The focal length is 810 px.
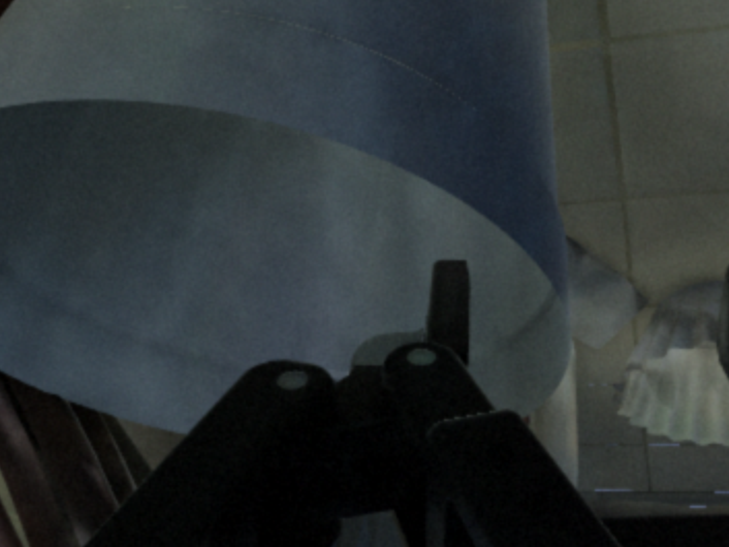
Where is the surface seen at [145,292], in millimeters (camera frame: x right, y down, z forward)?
(-63, 4, 245)

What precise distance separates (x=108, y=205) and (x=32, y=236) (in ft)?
0.092

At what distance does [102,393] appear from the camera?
0.230 meters

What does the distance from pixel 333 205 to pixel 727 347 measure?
154mm

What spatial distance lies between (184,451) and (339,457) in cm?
2.4

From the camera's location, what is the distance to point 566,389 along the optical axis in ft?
1.709

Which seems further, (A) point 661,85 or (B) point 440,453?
(A) point 661,85

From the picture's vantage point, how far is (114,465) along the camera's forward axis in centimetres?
22.3

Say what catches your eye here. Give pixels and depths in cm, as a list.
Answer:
- translucent plastic container [81, 215]: 23.6 cm

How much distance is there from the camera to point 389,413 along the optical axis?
0.119m

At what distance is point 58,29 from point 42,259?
103 millimetres

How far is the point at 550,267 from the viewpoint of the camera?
0.146m

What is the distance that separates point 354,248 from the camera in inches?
10.54

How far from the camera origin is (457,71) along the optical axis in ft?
0.472

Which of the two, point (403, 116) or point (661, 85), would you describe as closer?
point (403, 116)

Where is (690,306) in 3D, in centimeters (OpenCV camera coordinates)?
(19.2, 1.9, 46.7)

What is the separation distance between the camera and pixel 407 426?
111 mm
